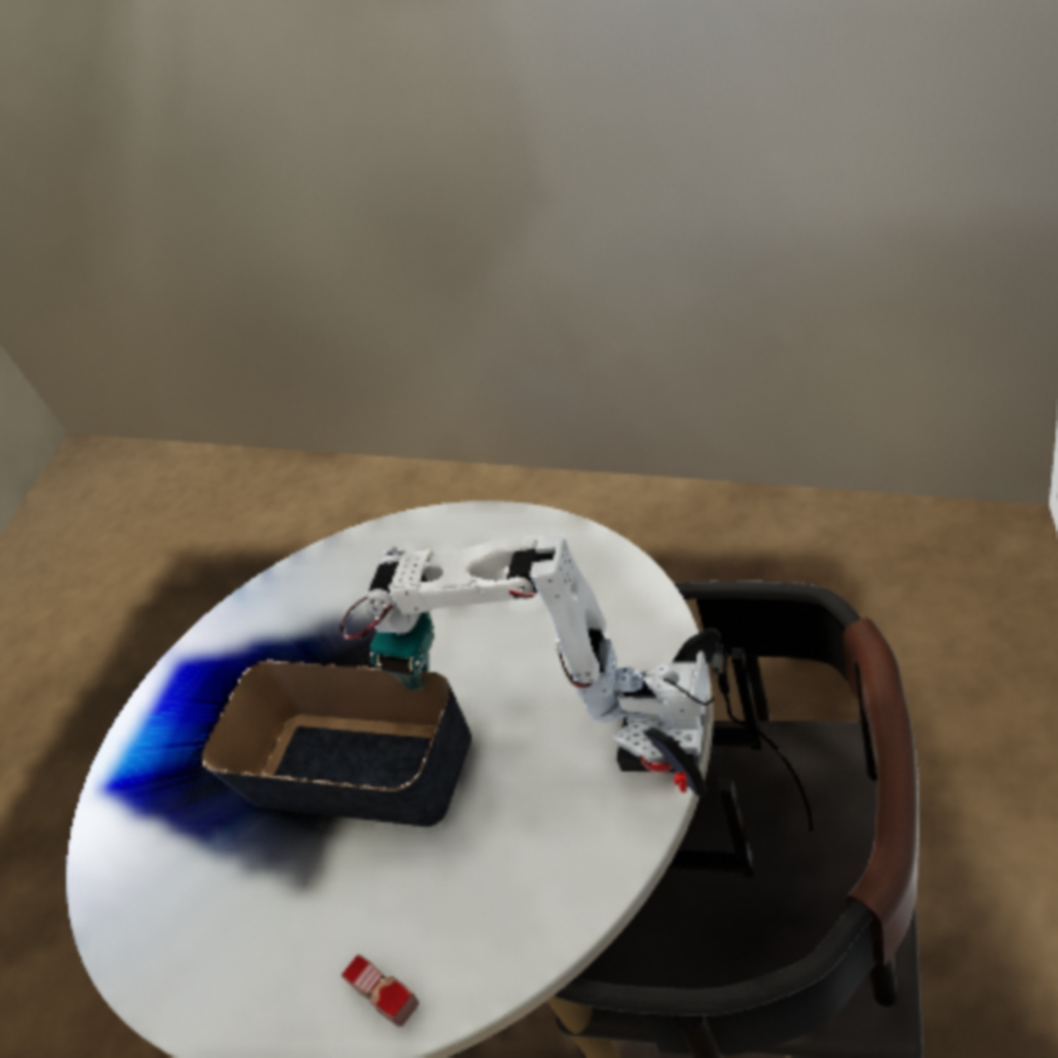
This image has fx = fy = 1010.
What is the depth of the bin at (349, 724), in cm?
106.2
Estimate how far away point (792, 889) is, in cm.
117.9
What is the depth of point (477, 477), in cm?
263.3
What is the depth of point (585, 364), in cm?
229.6
